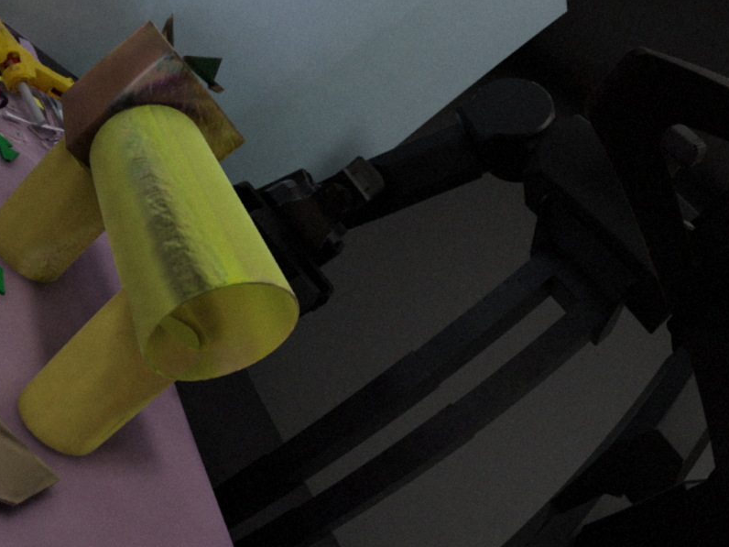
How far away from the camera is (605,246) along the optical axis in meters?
0.518

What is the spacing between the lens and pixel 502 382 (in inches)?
23.50

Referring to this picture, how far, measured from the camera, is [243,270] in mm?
138

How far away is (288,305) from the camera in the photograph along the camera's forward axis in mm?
170

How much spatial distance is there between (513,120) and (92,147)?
1.800 ft

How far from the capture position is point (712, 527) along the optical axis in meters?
0.144

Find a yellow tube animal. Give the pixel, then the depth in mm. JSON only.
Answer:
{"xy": [155, 116], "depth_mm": 181}

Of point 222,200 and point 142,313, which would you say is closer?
point 142,313

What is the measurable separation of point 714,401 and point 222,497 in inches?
27.56

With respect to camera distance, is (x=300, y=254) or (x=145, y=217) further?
(x=300, y=254)

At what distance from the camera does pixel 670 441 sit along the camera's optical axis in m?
0.353

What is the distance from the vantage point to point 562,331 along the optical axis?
59.8cm

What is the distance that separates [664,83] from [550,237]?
25.19 inches

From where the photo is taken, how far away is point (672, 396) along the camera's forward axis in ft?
1.243

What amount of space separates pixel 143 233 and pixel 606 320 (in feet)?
1.902

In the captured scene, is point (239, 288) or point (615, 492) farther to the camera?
point (615, 492)

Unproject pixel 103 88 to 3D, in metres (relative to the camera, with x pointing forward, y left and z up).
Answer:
(0.189, 0.120, 0.092)

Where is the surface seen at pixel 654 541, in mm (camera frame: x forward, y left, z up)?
(177, -149, -124)
